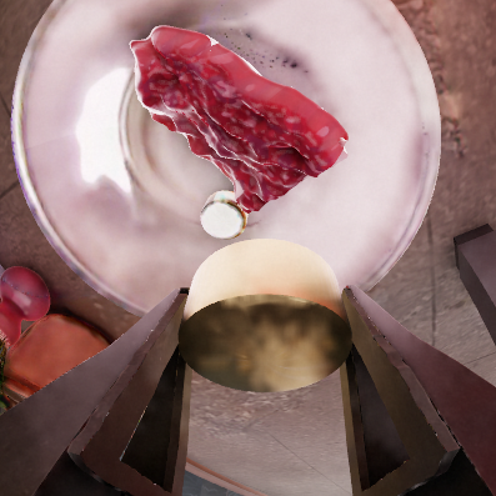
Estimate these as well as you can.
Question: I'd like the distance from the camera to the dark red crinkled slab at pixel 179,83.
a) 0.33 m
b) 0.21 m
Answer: b)

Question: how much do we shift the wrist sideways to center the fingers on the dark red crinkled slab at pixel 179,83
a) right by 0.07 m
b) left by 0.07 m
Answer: b)

